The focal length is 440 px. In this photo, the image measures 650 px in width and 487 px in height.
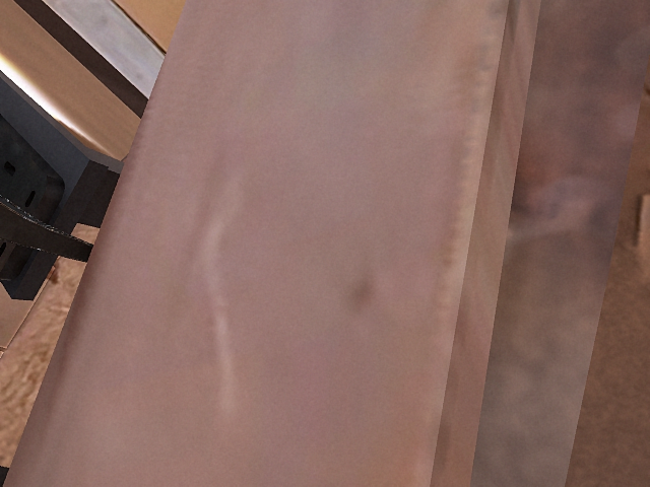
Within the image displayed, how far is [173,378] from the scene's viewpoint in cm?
12.8

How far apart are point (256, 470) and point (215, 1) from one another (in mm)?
163

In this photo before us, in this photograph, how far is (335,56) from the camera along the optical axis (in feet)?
0.441

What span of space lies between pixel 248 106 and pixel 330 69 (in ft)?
0.100

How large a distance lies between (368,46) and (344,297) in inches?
2.96

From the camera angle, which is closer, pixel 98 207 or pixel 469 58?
pixel 469 58

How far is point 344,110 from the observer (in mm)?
127

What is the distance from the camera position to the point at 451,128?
111 mm

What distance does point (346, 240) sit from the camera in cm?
11.5

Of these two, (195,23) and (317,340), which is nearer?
(317,340)

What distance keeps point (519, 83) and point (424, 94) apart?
0.029 meters

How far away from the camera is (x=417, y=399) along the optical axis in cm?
9.7

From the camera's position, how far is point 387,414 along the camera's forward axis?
99 millimetres

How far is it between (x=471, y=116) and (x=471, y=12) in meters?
0.031

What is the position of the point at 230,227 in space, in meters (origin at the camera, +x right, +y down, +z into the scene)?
(-0.029, -0.005, 0.135)

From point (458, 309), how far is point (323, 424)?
42mm

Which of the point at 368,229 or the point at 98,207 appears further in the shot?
the point at 98,207

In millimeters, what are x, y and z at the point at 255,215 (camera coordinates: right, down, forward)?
(-21, -8, 131)

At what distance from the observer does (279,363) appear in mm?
114

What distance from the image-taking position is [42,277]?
0.856 feet

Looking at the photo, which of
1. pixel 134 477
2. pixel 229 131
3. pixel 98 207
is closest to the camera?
pixel 134 477

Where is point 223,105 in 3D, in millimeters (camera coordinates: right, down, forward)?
(-35, -48, 151)

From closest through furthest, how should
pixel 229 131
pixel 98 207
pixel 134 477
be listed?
pixel 134 477
pixel 229 131
pixel 98 207
